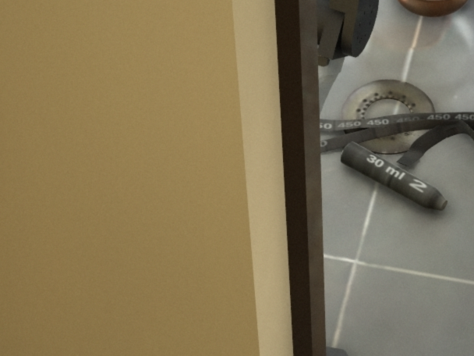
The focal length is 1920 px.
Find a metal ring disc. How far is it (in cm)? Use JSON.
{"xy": [355, 98], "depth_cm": 204.1}
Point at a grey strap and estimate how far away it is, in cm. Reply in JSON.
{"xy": [377, 121], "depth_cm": 201.6}
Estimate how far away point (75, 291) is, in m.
1.077
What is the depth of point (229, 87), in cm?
90.7
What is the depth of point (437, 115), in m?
2.018
